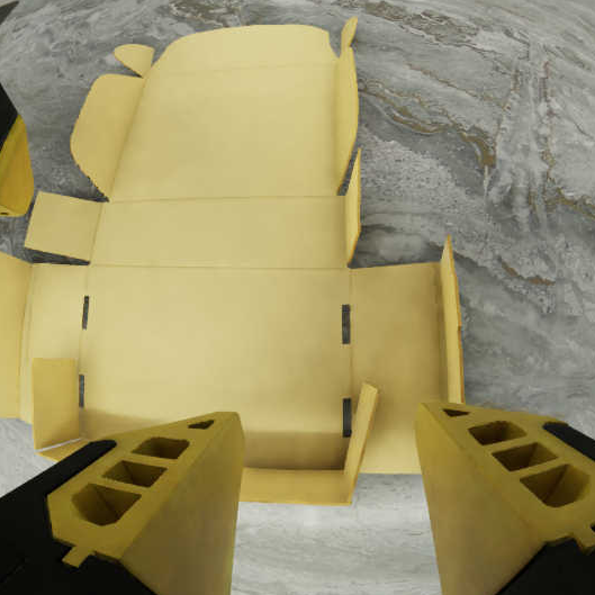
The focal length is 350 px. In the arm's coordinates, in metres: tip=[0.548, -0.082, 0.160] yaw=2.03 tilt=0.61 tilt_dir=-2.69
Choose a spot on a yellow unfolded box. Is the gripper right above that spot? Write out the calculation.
Yellow unfolded box: pixel (252, 223)
Where the gripper would land: (328, 397)
Error right in the picture ≈ -0.036 m
Error up in the picture ≈ 0.087 m
Picture right, in the arm's axes = (cos(yaw), sin(yaw)) = (cos(2.03), sin(2.03)) = (-0.443, 0.896)
Picture up, in the arm's axes = (-sin(yaw), cos(yaw)) = (-0.896, -0.443)
Move = error right · picture right + error up · picture up = -0.036 · (-0.443, 0.896) + 0.087 · (-0.896, -0.443) = (-0.062, -0.071) m
Goal = tip + move = (0.548, -0.082) + (-0.062, -0.071) = (0.486, -0.153) m
Length of the move = √((-0.062)² + (-0.071)²) = 0.094 m
Lined up (within 0.02 m)? 0.094 ≥ 0.02, so no
